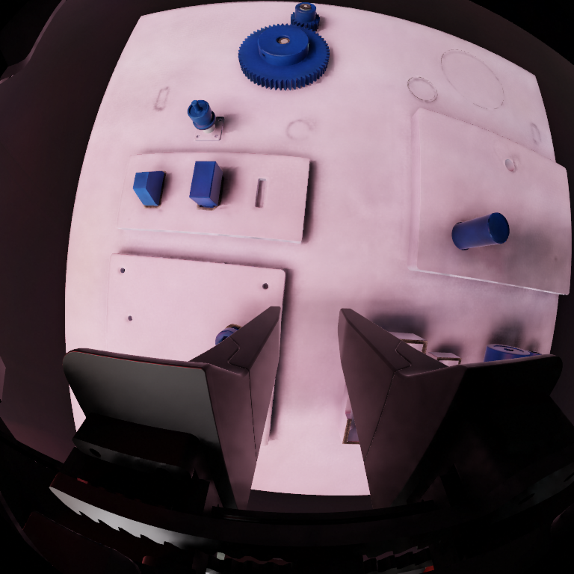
What's the left-right and up-down distance between where the gripper is pointing and the blue stepped cylinder at (208, 117)? Roughly is fine.
=> left: 6 cm, up: 9 cm
How much distance separates the camera from the blue block at (146, 192)? Roughly is fine.
=> 14 cm
Which of the blue short cylinder at (479, 229) and the small blue gear at (313, 20) sits nearer to my fingertips?
=> the blue short cylinder
Lateral offset direction of the blue disc at (273, 58) relative to the TCP: left or right?
=> left
What three-part shift, in the hand's frame, reaches the surface at (344, 222)? Roughly is fine.
=> right: 2 cm, up: 3 cm, forward: 7 cm
After going 10 cm forward, am I still short of the blue stepped cylinder at (208, 117)? Yes or no?
=> no
Work out how far left or right the blue block at (146, 192) is from the claw. Roughly is fine.
=> left: 9 cm
